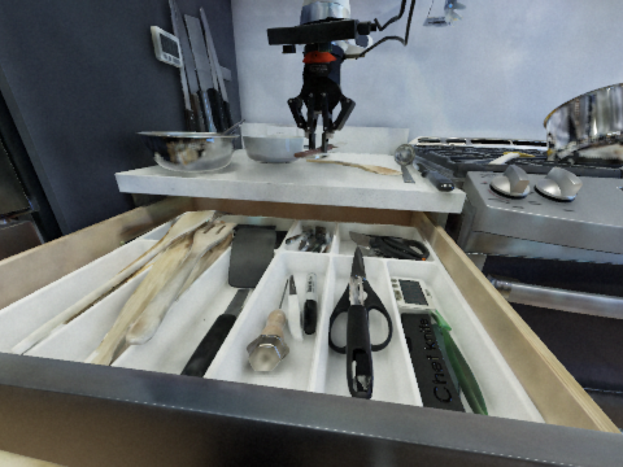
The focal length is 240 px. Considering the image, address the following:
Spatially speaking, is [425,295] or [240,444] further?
[425,295]

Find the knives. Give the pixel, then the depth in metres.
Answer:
(187, 113), 0.687 metres

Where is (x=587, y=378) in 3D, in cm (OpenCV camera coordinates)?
(58.3, 30.5, 48.4)

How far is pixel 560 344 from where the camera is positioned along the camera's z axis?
0.460 m

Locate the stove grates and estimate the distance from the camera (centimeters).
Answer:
(531, 167), 42.7 centimeters

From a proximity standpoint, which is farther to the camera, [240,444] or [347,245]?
[347,245]

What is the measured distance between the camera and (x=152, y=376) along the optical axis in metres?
0.157

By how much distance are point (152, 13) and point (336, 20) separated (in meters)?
0.486

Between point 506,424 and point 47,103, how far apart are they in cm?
64.5

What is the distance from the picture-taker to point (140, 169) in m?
0.558

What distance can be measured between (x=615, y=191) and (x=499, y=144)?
0.595 m

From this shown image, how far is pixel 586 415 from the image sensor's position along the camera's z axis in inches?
6.13

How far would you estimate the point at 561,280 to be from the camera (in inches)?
16.02

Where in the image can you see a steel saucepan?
(613, 113)

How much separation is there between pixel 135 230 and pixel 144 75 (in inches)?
13.56

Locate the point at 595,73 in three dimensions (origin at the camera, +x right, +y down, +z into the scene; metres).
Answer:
(0.987, -0.554, 0.797)

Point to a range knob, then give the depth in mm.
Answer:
(510, 187), 363 mm

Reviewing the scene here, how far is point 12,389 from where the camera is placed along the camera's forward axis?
0.156 metres

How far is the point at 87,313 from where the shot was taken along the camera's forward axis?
0.999 ft

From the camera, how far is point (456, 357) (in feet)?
0.894

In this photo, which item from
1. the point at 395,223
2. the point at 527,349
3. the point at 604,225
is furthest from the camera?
the point at 395,223
